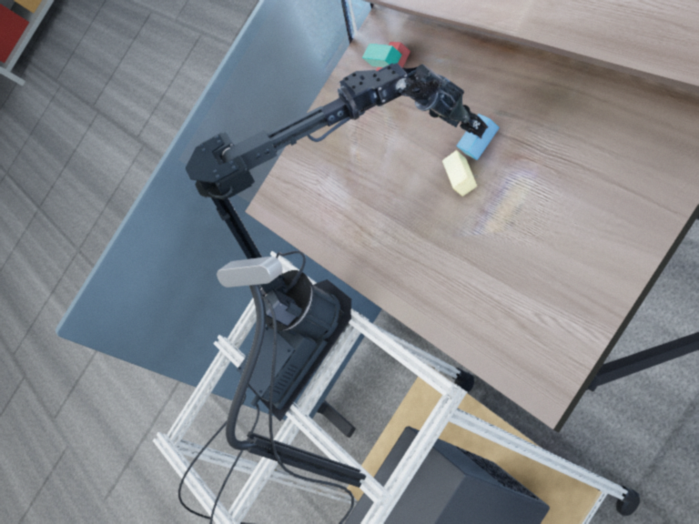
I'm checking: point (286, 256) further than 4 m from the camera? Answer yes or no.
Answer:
No
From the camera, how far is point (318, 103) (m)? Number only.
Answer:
1.67
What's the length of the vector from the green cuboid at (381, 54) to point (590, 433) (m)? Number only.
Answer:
0.91
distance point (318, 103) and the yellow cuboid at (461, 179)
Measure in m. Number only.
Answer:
0.45
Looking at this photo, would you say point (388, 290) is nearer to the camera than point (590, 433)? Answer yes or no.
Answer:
Yes
